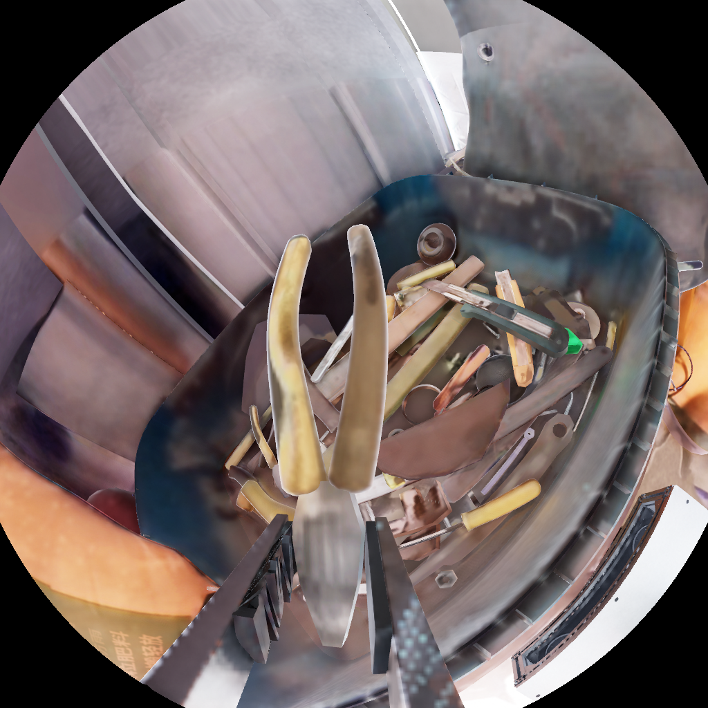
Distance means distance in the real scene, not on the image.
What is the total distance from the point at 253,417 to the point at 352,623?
0.280m

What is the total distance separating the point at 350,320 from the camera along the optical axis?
374mm

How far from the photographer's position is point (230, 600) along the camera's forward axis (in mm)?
33

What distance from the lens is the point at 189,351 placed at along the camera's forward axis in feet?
1.071

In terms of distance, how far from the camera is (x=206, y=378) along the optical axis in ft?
1.015

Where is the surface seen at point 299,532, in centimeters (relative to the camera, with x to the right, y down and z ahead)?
(-1.6, 5.4, 6.8)

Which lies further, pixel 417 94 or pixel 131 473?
pixel 131 473

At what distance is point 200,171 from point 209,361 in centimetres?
23.8

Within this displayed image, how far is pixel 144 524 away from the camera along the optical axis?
0.629ft

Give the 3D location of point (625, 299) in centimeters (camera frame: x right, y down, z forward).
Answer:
(30.3, -6.1, 18.8)

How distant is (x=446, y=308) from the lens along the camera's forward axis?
0.343 m

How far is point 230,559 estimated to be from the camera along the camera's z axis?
237 millimetres

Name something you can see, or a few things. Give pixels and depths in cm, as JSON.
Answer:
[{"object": "reddish brown flat blade", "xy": [452, 449], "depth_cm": 21.4}, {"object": "yellow handled screwdriver", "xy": [485, 510], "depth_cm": 17.9}, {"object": "long yellow strip", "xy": [451, 326], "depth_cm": 30.9}]

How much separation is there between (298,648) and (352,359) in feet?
1.073

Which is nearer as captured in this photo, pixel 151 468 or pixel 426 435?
pixel 426 435

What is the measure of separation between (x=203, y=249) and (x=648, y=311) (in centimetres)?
46.1

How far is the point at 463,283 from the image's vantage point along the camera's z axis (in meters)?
0.337

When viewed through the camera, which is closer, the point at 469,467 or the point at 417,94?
the point at 469,467
